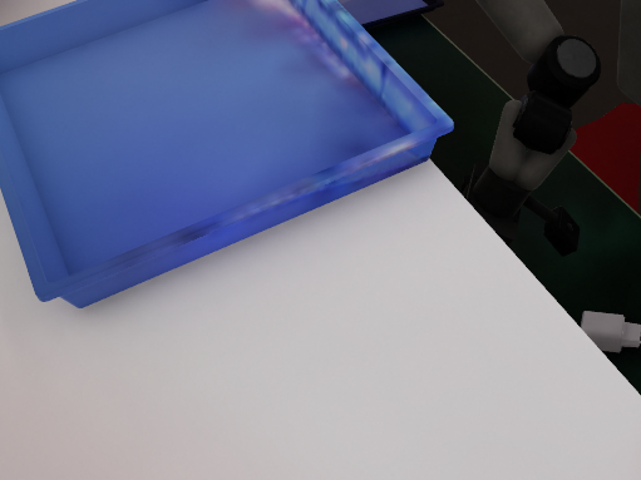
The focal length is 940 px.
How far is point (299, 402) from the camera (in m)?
0.555
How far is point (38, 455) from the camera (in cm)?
54.9
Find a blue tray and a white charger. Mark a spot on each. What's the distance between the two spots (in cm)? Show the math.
Blue tray: at (168, 89), depth ≈ 78.1 cm
White charger: at (619, 333), depth ≈ 109.6 cm
Gap in the image plane ≈ 48.8 cm
Depth gap = 109.6 - 78.1 = 31.5 cm
Straight-line distance = sqrt(gap in the image plane^2 + depth gap^2) = sqrt(48.8^2 + 31.5^2) = 58.1 cm
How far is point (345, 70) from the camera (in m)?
0.774
